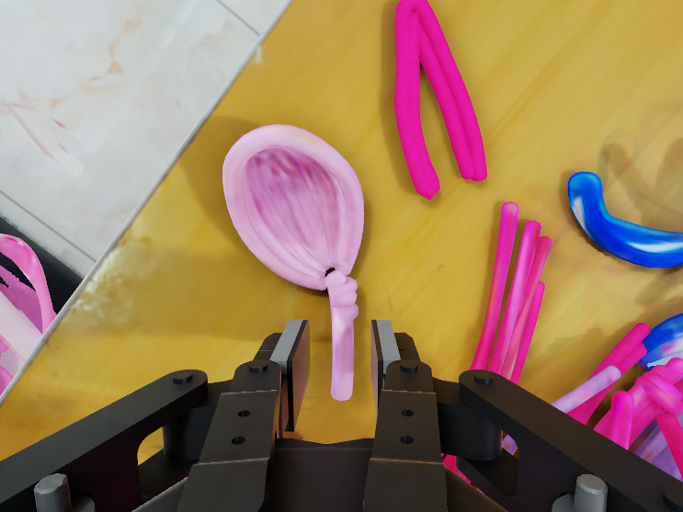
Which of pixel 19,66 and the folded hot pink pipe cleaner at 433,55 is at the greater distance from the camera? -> Pixel 19,66.
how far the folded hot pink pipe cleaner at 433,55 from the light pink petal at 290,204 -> Roughly 2.9 in.
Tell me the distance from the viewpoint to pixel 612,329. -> Roughly 7.4 in.
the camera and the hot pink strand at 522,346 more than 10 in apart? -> No.
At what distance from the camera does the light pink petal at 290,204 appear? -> Roughly 6.9 in.
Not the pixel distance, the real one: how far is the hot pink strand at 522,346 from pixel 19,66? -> Roughly 28.5 in.
